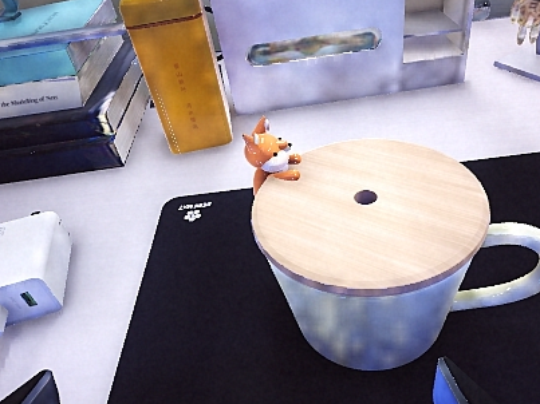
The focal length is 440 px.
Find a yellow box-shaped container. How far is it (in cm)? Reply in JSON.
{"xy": [174, 80], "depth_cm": 35.6}
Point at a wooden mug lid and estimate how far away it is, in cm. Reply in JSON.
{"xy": [398, 230], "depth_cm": 17.8}
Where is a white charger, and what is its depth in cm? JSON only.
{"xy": [40, 249], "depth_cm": 27.1}
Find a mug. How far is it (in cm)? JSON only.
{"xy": [402, 333], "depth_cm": 18.8}
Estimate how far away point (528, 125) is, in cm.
37.2
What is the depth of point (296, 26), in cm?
39.2
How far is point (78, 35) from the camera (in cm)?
37.7
